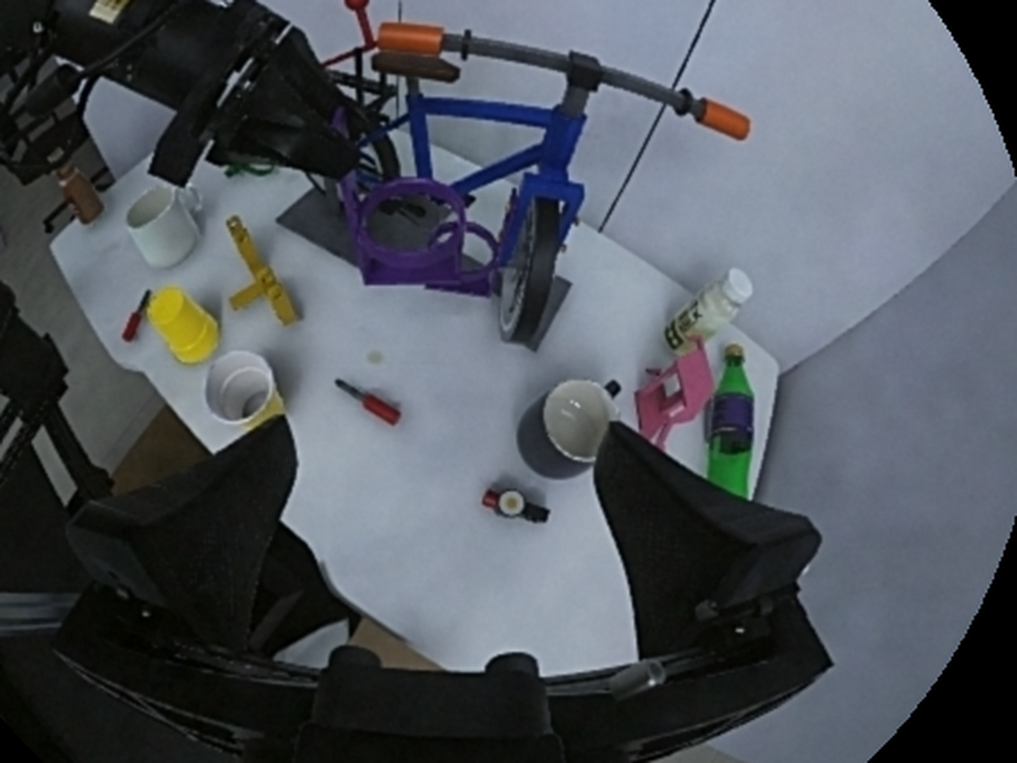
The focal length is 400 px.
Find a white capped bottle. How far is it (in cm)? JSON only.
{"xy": [719, 302], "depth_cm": 39.8}
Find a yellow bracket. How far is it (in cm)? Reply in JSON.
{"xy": [250, 259], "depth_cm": 45.7}
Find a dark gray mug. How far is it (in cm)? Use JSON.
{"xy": [549, 451], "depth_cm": 34.5}
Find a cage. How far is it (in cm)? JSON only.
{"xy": [388, 270], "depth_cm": 31.0}
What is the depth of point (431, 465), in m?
0.403
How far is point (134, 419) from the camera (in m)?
1.059
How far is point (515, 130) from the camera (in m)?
0.535
